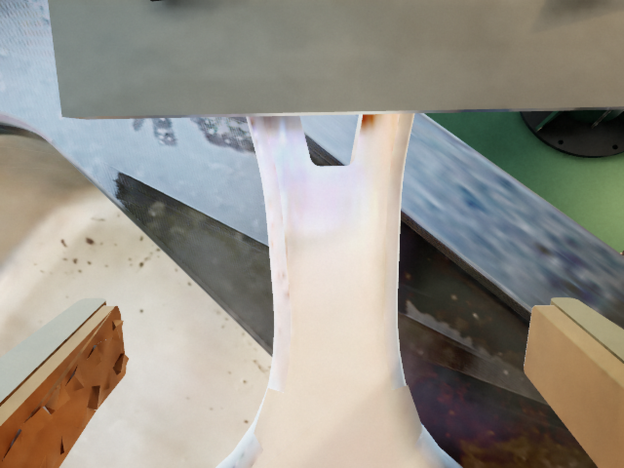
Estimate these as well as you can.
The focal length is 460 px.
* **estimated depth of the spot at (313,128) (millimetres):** 195
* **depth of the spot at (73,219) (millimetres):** 393
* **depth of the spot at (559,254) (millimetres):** 169
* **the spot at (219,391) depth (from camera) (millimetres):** 368
